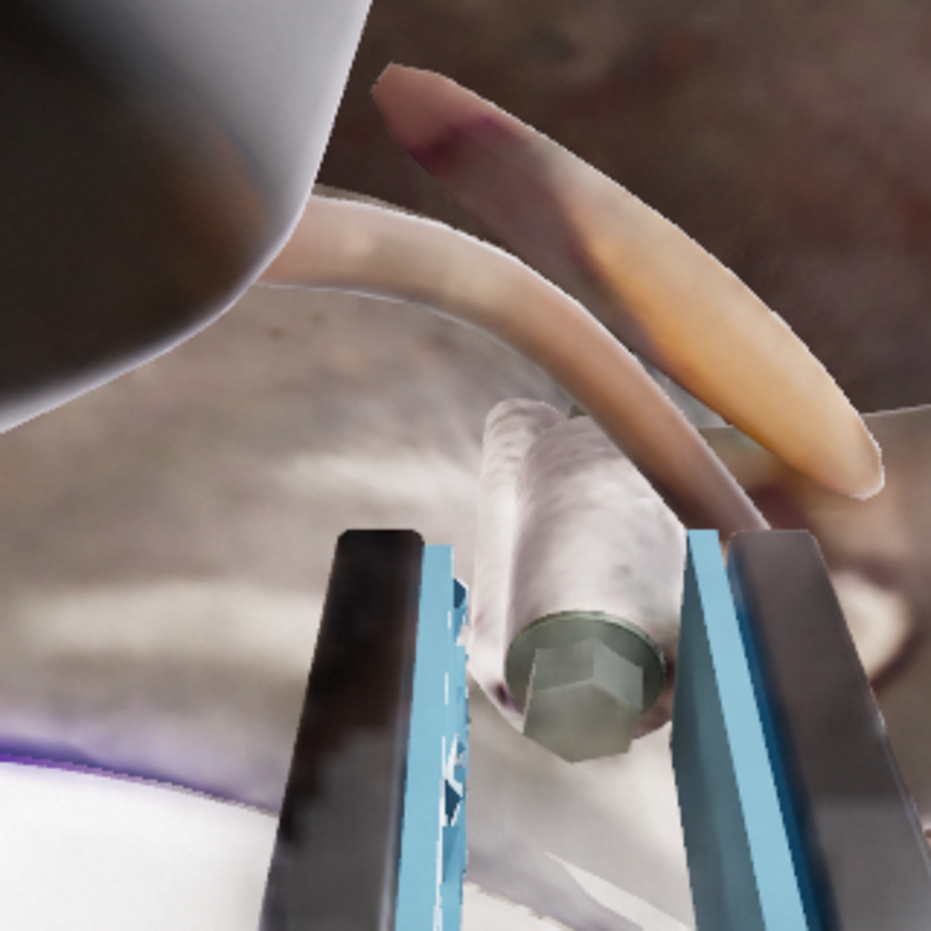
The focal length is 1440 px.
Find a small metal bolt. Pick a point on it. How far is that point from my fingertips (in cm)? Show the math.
Where the fingertips would meet: pixel (573, 641), depth ~ 10.5 cm
Small metal bolt: pixel (560, 661), depth ~ 10.5 cm
Ahead = object depth - fingertip depth = 10.5 - 10.5 = 0.0 cm
Right of the fingertips ~ -0.1 cm
Down from the fingertips ~ 0.1 cm
Distance = sqrt(ahead**2 + right**2 + down**2) = sqrt(0.0**2 + (-0.1)**2 + 0.1**2) = 0.1 cm
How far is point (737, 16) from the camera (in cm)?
16.2
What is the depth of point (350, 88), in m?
0.170
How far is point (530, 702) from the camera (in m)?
0.104
